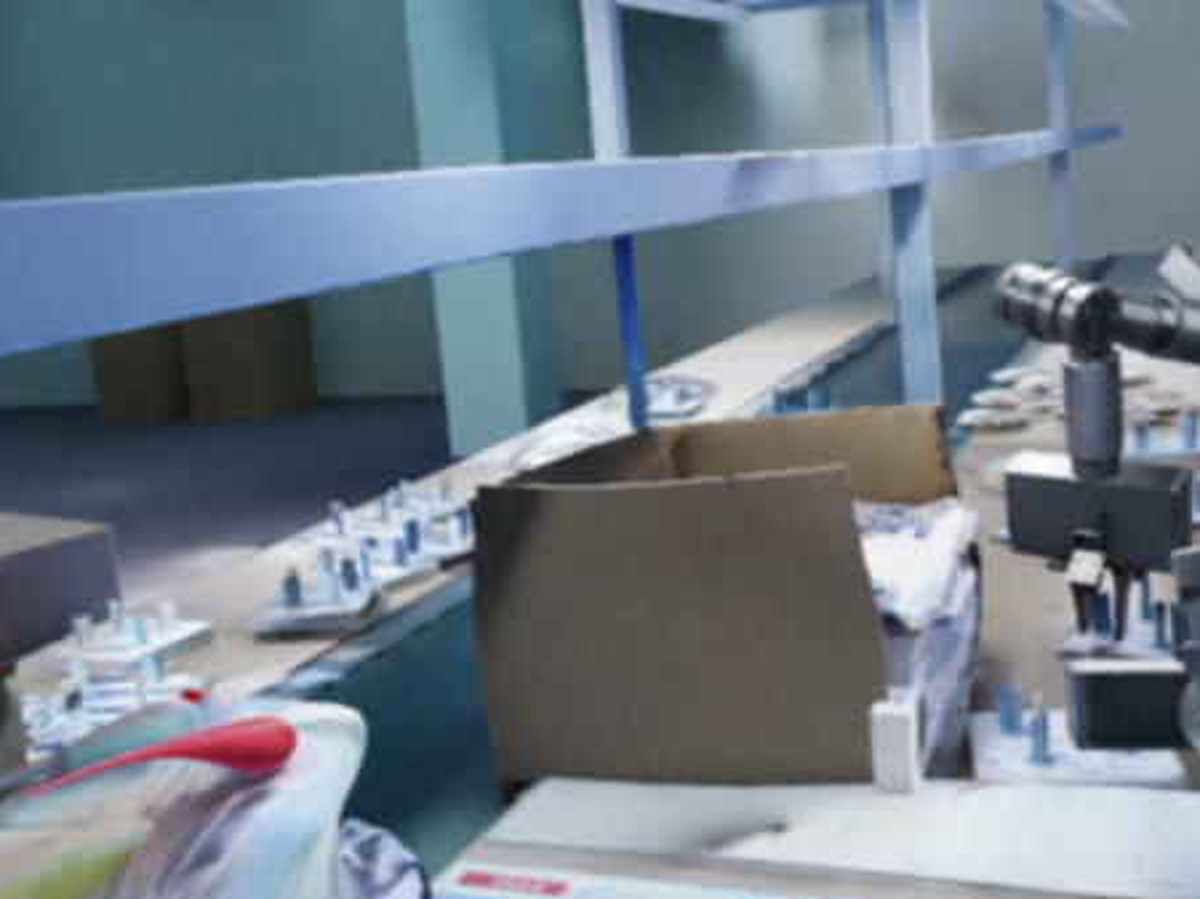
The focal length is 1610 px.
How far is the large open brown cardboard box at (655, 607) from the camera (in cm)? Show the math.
Physical span ≈ 30.6 cm
Endpoints: (474, 619), (874, 594)
Span in pixels = √((874 - 474)² + (619 - 594)²) = 401 px
Distance from the camera = focal length · physical span / span in pixels = 1610 · 30.6 / 401 = 122.9 cm
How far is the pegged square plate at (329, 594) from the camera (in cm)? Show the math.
Physical span ≈ 13.9 cm
Endpoints: (266, 598), (383, 592)
Span in pixels = √((383 - 266)² + (598 - 592)²) = 117 px
Distance from the camera = focal length · physical span / span in pixels = 1610 · 13.9 / 117 = 191.3 cm
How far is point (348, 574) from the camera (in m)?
1.92
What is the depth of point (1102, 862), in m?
1.01
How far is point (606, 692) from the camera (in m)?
1.21
